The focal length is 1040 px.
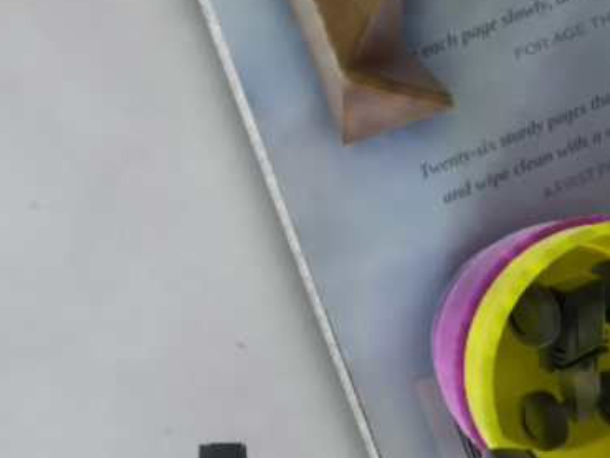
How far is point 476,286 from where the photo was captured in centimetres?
20.9

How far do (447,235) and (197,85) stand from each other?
6.8 centimetres

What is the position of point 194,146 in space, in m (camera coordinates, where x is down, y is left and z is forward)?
(-0.019, 0.026, 0.245)

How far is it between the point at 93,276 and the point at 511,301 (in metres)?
0.100

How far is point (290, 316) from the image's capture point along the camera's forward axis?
0.252m

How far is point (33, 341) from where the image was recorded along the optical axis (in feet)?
0.785

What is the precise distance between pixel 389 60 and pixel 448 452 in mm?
93

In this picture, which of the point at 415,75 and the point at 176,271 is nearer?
the point at 415,75

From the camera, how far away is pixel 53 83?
0.778 feet

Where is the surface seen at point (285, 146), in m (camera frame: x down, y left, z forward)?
(-0.018, 0.005, 0.235)

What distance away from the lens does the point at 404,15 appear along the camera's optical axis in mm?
239

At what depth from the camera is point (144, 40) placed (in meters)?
0.241

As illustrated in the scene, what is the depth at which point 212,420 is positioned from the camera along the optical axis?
0.818 ft

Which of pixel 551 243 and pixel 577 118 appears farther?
pixel 577 118

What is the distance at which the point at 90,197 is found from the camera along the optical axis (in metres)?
0.240

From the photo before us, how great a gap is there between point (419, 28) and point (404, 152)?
0.091 ft

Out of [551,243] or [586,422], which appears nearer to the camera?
[551,243]
